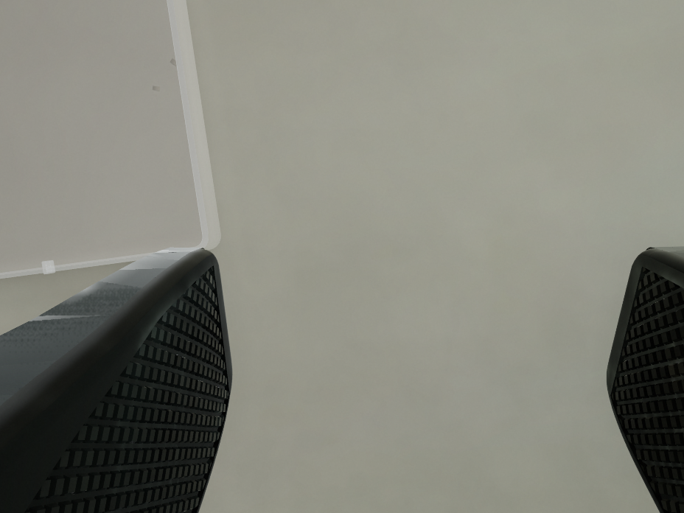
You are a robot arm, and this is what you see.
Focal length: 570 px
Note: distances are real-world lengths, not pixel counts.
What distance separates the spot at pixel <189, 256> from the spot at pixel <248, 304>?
around 10.5 centimeters
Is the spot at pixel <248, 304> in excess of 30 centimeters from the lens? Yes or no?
no
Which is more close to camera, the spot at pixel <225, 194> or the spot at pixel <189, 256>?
the spot at pixel <189, 256>
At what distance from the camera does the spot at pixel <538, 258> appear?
around 16.2 centimeters
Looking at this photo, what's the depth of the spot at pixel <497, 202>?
around 16.1 centimeters
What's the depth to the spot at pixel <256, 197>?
around 16.4 centimeters
